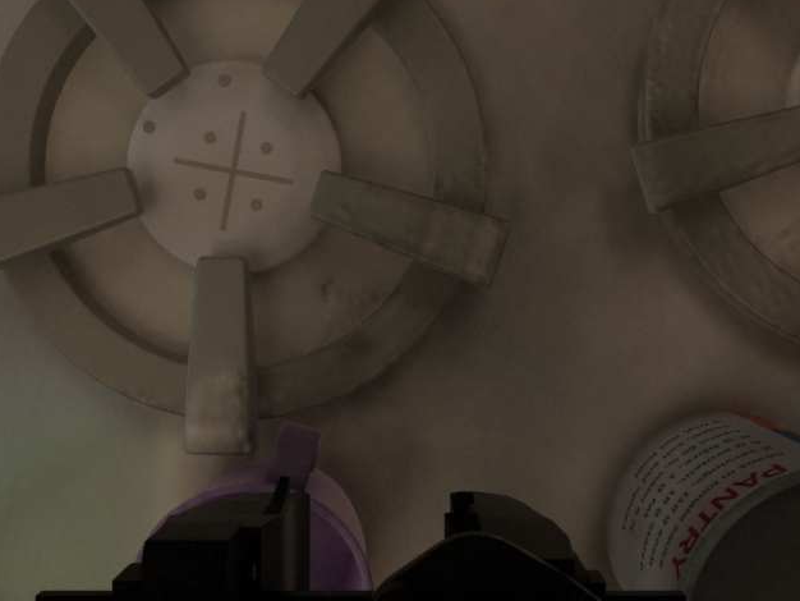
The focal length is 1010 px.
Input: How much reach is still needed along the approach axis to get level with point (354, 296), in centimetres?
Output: 7 cm
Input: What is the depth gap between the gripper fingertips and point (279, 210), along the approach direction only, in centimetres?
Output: 6 cm
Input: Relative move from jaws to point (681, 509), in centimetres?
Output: right by 6 cm, up by 0 cm, forward by 2 cm
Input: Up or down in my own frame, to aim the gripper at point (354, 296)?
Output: up
